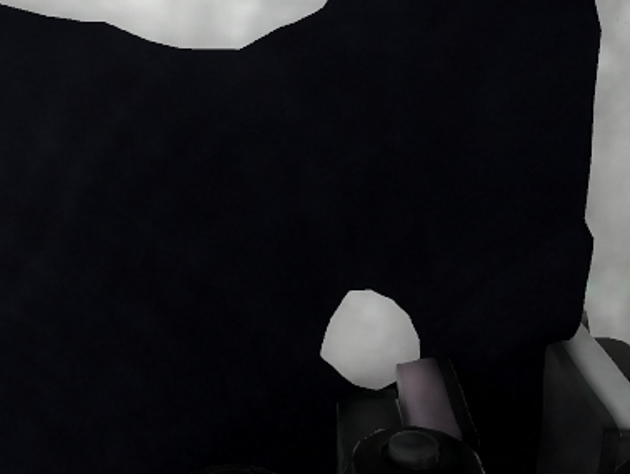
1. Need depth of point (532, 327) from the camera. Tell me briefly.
Seen from the camera, point (532, 327) lies at a depth of 148 millimetres.
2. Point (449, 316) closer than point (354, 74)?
No
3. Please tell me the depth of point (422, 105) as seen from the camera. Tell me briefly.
Measured from the camera, point (422, 105) is 119 millimetres away.
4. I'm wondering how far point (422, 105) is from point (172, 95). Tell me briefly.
The distance from point (172, 95) to point (422, 105) is 25 millimetres.
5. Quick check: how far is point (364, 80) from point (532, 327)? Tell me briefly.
The vector from point (364, 80) to point (532, 327) has a length of 46 millimetres.
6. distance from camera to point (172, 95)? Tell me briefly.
Point (172, 95) is at a depth of 108 millimetres.
